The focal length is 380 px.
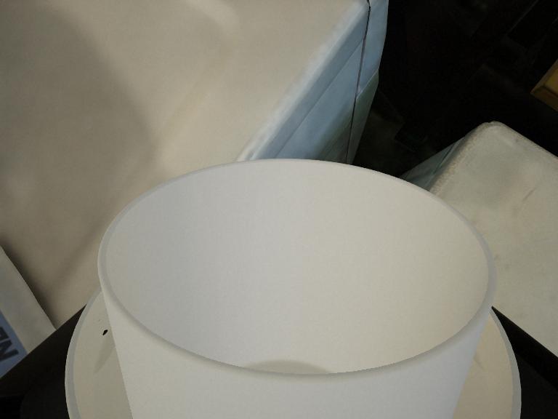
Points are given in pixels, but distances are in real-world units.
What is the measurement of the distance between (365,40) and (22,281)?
23.5 cm

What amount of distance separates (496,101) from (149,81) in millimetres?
1190

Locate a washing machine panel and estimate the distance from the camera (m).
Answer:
(373,47), 0.257 m

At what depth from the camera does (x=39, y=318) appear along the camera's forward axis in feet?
0.636

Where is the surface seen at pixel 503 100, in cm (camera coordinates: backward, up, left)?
(-112.0, 32.0, -66.1)

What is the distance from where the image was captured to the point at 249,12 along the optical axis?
0.634 ft

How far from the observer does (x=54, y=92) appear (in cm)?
21.2

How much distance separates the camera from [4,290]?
0.618ft

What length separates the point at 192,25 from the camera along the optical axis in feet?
0.657

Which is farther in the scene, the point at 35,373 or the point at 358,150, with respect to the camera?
the point at 358,150

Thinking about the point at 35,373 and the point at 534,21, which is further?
the point at 534,21

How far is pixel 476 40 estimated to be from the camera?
1.049 meters

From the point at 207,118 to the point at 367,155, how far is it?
1.036 meters

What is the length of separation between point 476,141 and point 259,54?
0.518 feet

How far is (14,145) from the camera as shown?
214mm

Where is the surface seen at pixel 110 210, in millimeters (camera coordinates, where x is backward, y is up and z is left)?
(-202, -1, 90)

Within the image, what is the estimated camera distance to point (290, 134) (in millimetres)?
220

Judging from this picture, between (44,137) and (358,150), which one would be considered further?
(358,150)
